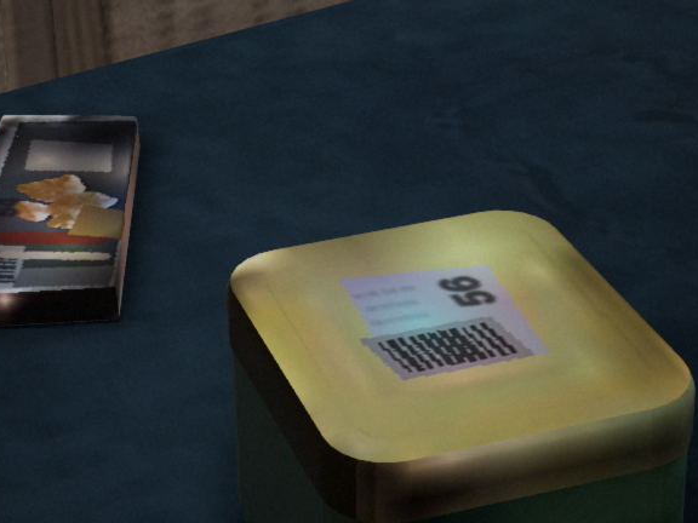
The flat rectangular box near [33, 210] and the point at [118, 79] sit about 9 centimeters from each other.
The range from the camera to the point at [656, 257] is 60 centimeters.
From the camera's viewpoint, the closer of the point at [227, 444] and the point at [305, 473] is the point at [305, 473].
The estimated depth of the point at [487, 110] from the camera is 67 centimeters.
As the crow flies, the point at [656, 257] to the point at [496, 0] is 15 centimeters.
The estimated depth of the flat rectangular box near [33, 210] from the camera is 60 centimeters.
